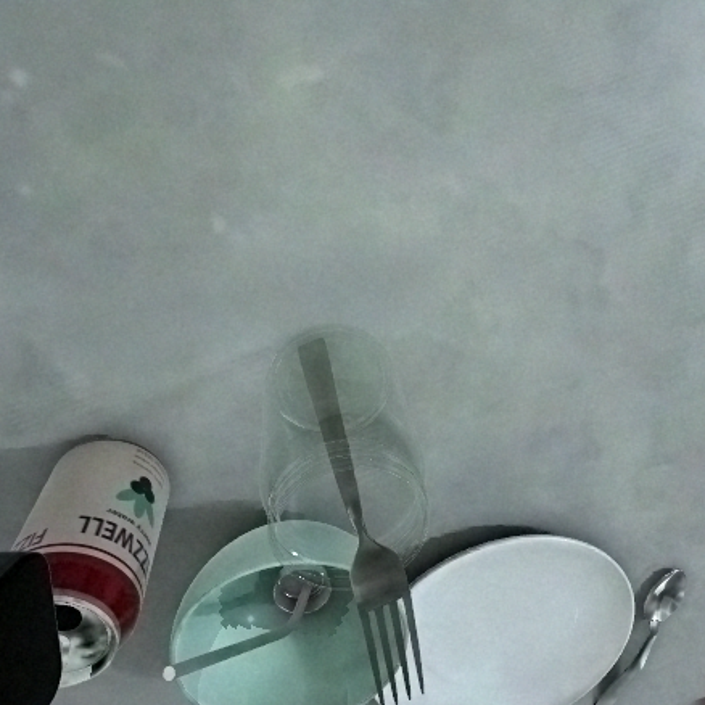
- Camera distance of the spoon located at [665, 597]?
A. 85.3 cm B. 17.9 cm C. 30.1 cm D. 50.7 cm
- D
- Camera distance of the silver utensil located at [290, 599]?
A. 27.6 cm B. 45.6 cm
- B
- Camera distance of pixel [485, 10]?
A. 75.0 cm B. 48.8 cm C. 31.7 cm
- C
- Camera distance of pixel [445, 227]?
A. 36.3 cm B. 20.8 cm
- A
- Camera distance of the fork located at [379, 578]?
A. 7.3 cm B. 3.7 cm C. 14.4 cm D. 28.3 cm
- D
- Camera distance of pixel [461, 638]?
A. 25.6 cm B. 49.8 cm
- B
